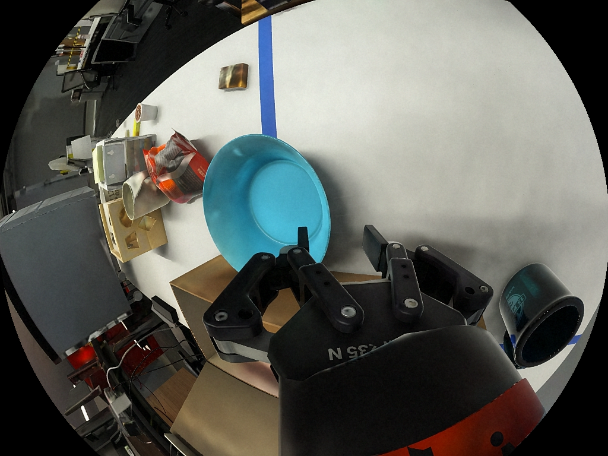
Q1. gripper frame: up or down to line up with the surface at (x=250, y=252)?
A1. down

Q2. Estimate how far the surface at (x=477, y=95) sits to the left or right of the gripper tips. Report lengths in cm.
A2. 16.1 centimeters to the right

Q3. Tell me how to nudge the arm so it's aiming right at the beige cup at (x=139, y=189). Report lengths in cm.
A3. 33.5 centimeters to the left; 1.8 centimeters up

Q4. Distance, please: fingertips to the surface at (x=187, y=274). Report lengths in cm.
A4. about 26.8 centimeters

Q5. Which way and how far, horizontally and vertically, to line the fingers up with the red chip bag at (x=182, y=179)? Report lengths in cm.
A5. 21.8 centimeters to the left; 2.9 centimeters up

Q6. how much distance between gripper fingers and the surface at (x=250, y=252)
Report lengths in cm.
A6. about 15.7 centimeters

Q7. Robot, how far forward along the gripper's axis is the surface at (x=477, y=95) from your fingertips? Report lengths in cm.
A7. about 2.3 centimeters

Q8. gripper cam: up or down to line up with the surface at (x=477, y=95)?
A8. up

